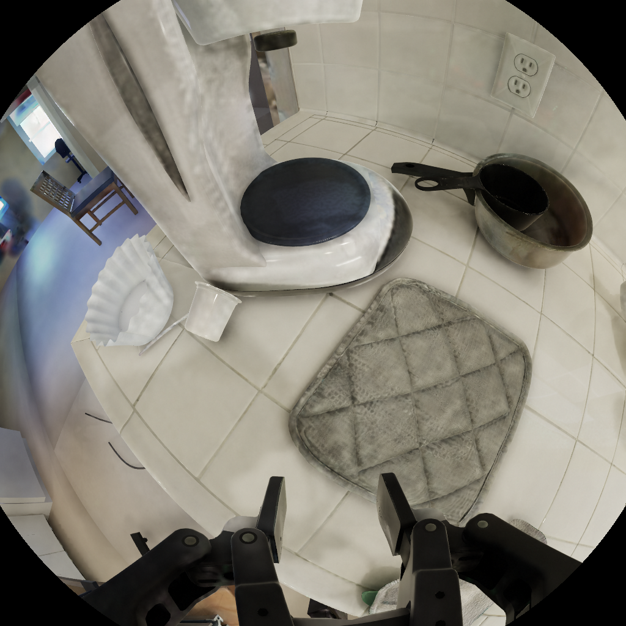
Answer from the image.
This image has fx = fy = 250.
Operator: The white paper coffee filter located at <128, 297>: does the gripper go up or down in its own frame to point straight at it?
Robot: up
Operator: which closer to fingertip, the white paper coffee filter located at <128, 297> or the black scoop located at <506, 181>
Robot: white paper coffee filter
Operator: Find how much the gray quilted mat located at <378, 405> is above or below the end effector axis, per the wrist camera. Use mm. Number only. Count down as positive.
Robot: -13
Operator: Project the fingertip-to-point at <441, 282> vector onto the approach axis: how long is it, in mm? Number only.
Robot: 133
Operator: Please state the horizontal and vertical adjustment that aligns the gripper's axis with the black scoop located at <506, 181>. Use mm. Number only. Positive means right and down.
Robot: 243, -260
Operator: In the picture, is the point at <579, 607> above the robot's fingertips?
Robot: no
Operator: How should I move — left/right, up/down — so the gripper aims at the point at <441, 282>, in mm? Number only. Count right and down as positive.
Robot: 123, -120
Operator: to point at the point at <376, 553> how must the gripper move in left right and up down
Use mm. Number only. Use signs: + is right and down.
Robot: 46, 120
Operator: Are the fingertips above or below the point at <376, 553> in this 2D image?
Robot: above
